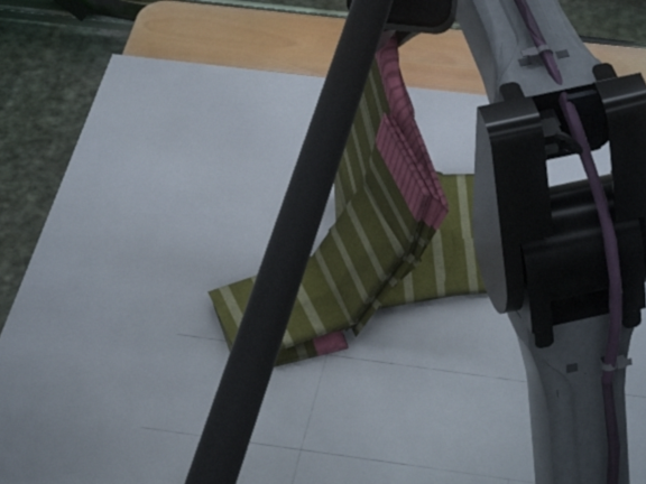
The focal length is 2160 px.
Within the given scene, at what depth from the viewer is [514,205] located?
1.138 m

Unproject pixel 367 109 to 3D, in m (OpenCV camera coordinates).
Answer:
(0.033, -0.100, 1.617)

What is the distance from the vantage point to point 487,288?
3.953ft

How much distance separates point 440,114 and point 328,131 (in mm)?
1086

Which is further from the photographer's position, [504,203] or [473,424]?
[473,424]

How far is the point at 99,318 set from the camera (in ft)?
5.453

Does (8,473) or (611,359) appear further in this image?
(8,473)

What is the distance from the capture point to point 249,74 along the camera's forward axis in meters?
1.842

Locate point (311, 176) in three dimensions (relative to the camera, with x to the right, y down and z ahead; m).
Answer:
(-0.004, -0.021, 0.702)

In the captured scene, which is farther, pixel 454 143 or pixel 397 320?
pixel 454 143

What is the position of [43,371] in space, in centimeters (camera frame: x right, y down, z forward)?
(-21.1, 9.8, 162.9)

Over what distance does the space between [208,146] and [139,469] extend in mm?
333

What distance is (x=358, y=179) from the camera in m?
1.645

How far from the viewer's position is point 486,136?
1.127 m

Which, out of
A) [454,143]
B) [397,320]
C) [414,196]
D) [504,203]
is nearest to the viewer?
[504,203]

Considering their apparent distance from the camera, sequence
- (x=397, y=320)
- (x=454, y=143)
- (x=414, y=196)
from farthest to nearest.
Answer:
1. (x=454, y=143)
2. (x=397, y=320)
3. (x=414, y=196)

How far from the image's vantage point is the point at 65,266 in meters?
1.701

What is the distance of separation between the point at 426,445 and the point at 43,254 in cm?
35.8

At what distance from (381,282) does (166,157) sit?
10.61 inches

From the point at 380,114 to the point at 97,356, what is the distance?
284 mm

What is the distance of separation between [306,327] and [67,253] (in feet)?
0.709

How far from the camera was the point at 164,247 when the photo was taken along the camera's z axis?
5.611 ft

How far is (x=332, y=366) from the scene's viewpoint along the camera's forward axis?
162.0 centimetres
